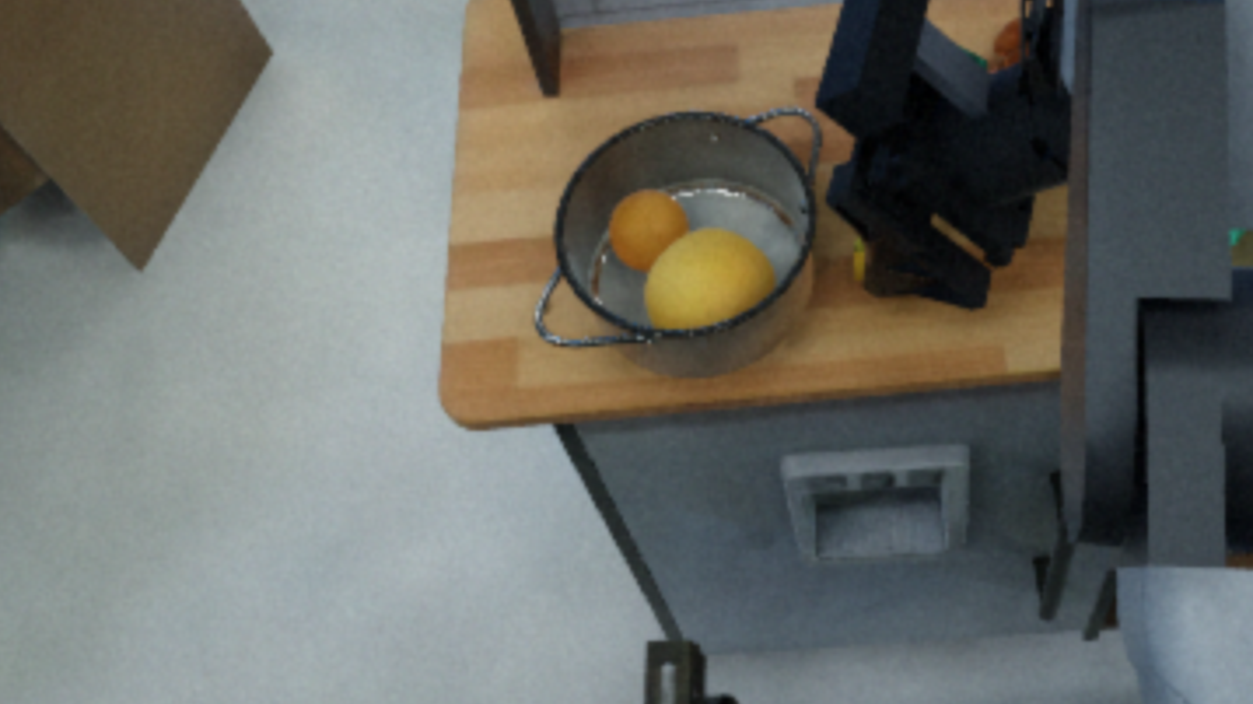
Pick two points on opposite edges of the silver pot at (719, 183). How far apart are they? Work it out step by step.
True span: about 13.5 cm
Edge pixels: (667, 374), (685, 112)
Span in the image = sqrt((685 - 667)^2 + (374 - 112)^2) = 263 px
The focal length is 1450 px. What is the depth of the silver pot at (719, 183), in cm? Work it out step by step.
Distance = focal length * true span / span in the image = 1450 * 13.5 / 263 = 74.4 cm
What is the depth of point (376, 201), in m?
1.507
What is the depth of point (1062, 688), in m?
1.209
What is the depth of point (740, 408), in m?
0.775
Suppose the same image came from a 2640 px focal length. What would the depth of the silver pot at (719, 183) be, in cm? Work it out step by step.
Distance = focal length * true span / span in the image = 2640 * 13.5 / 263 = 135.5 cm
